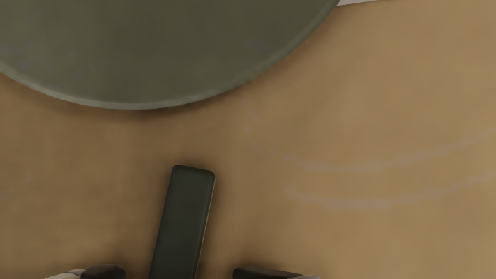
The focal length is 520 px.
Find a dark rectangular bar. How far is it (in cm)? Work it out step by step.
Location: (191, 188)
Edges: (157, 236), (202, 246)
Size in pixels = sqrt((202 - 157)**2 + (246 - 236)**2) = 46 px
Physical size ~ 2.0 cm
Depth = focal length * physical size / size in pixels = 520 * 2.0 / 46 = 22.6 cm
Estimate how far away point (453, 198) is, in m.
0.23
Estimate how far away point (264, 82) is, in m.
0.25
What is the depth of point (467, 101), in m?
0.24
